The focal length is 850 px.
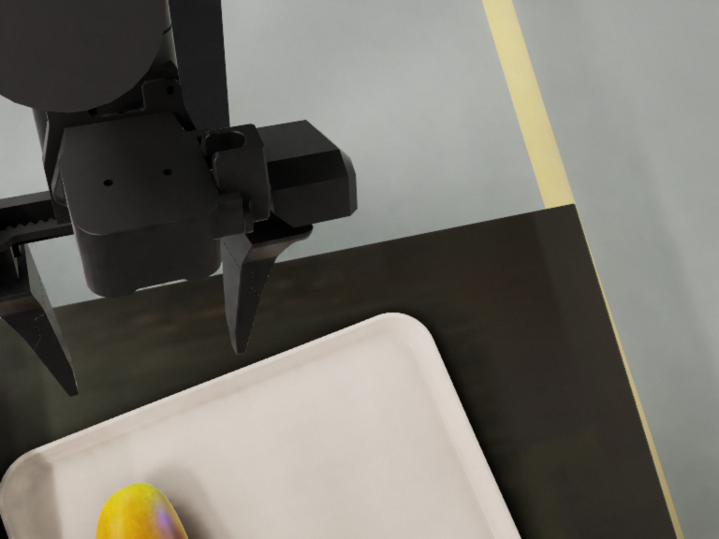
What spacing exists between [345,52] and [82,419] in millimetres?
1121

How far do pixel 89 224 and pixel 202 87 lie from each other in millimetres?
765

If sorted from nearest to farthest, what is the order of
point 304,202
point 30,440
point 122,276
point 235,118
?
point 122,276
point 304,202
point 30,440
point 235,118

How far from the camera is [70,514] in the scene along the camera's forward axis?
57.0cm

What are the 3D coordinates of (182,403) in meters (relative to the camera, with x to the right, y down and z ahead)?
(-0.123, 0.093, 0.590)

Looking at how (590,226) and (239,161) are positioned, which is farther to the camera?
(590,226)

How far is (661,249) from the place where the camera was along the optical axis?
1.554 metres

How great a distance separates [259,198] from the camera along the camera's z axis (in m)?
0.297

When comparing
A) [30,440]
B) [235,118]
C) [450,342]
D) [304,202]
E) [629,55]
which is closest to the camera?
[304,202]

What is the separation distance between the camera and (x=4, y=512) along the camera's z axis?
556mm

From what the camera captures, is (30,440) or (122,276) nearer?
(122,276)

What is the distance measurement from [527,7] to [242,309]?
4.632 ft

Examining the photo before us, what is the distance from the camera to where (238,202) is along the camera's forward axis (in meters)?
0.286

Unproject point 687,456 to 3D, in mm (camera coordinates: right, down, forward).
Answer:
(564, 321, 1465)

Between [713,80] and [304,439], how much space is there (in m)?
1.368

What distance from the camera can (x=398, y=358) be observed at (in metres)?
0.622

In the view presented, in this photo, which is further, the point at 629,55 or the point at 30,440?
the point at 629,55

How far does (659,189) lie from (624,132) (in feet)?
0.412

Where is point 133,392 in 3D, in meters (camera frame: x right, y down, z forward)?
(-0.158, 0.086, 0.597)

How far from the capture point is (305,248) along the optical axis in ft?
4.840

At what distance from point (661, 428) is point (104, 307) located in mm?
1141

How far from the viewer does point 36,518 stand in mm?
567

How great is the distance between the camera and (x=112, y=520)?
52.4cm
